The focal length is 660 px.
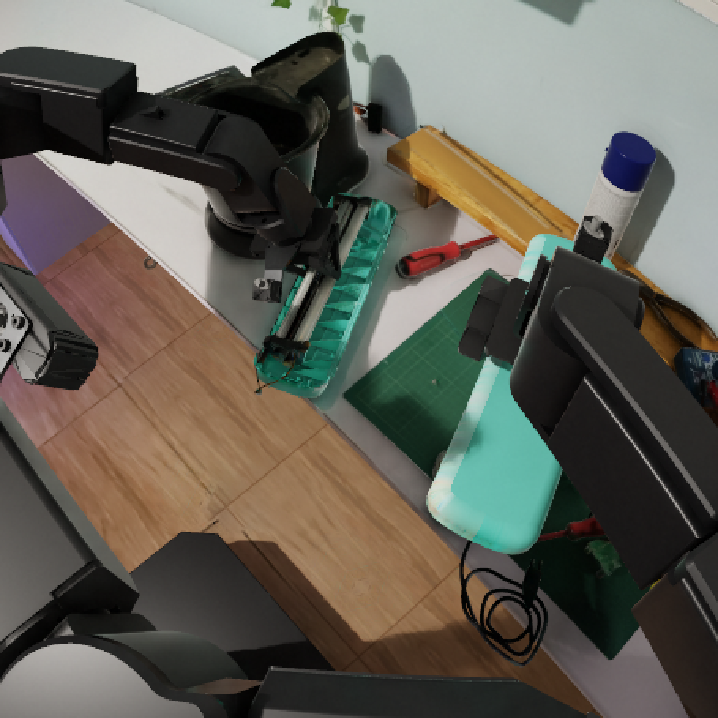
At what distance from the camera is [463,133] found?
0.977 meters

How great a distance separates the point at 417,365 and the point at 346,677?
59.4 cm

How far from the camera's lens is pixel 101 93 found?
0.613 m

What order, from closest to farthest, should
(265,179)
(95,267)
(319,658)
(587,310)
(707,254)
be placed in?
(587,310) < (265,179) < (707,254) < (319,658) < (95,267)

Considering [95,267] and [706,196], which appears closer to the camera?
[706,196]

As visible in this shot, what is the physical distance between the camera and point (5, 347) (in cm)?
30.2

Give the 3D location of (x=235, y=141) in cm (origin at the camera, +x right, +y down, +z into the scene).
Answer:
(-11.9, -23.0, 66.2)

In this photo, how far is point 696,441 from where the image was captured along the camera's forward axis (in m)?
0.300

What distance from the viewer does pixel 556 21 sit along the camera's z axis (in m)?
0.722

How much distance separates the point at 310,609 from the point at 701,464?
4.851 feet

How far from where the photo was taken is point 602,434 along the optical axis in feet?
1.070

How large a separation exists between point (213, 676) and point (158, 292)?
1.965 meters

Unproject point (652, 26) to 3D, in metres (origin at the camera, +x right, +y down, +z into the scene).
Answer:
(0.336, -0.370, 0.632)

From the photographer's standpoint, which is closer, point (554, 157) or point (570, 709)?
point (570, 709)

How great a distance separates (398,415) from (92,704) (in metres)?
0.593

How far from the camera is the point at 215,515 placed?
68.40 inches

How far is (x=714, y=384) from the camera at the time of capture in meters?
0.739

